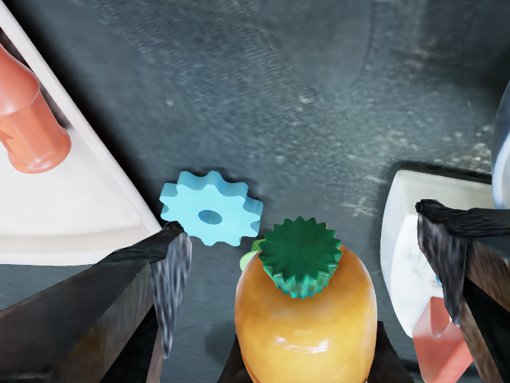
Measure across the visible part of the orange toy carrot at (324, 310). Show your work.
Physical size: about 3.2 cm
Edge pixels: (234, 310), (377, 310)
Size in the image = 377 - 234 = 143 px
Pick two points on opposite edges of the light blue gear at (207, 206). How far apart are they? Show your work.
Physical size: about 5.3 cm
Edge pixels: (162, 188), (259, 228)
Size in the image = sqrt((259 - 162)^2 + (228 - 188)^2) = 105 px
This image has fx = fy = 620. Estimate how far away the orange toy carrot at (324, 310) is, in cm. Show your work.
Distance from the camera = focal length * physical size / size in the image = 620 * 3.2 / 143 = 13.9 cm
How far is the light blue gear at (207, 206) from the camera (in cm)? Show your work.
Distance from the camera = focal length * physical size / size in the image = 620 * 5.3 / 105 = 31.3 cm
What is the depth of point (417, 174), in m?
0.277
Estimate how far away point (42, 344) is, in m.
0.086
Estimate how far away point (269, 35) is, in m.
0.235
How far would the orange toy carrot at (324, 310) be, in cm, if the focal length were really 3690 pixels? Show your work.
Distance from the camera = focal length * physical size / size in the image = 3690 * 3.2 / 143 = 82.6 cm
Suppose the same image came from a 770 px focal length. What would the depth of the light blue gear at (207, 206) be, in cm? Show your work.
Distance from the camera = focal length * physical size / size in the image = 770 * 5.3 / 105 = 38.9 cm
